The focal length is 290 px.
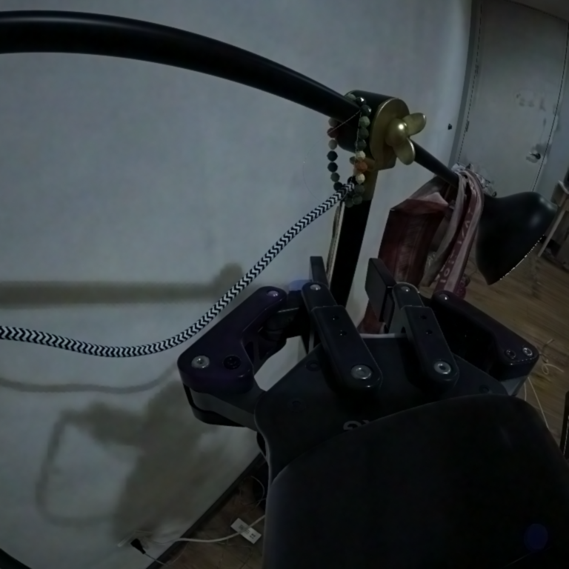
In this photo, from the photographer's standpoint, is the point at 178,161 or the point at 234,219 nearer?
the point at 178,161

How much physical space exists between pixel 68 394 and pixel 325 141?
1.861ft

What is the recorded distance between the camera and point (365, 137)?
0.150m

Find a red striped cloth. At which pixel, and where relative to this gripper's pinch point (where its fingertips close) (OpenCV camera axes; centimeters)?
(407, 220), offset (13.6, -8.2, 20.7)

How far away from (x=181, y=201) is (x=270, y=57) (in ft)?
0.740

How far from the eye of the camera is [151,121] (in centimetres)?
23.0

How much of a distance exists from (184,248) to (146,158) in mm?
123

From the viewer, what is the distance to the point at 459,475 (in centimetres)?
3.0

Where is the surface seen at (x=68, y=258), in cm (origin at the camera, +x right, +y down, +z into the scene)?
(-19.9, -2.4, 21.8)

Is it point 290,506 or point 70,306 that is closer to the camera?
point 290,506

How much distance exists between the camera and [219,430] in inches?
24.92

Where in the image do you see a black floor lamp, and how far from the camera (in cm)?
[243, 63], 9.1 cm

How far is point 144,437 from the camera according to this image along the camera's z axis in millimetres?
405

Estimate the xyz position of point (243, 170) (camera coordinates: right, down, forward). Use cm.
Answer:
(-5.5, -15.1, 36.6)

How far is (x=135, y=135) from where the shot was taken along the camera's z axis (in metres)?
0.224

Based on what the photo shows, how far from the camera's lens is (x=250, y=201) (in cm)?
40.5

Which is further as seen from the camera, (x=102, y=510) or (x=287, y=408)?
(x=102, y=510)

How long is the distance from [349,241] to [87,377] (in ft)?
1.051

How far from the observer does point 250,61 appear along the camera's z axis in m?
0.092
